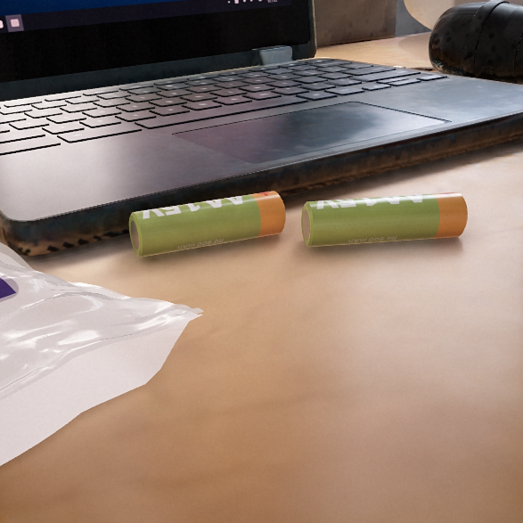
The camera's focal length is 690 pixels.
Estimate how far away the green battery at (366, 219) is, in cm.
21.6
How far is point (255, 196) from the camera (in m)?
0.227
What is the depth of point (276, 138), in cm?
29.4
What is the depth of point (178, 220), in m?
0.218
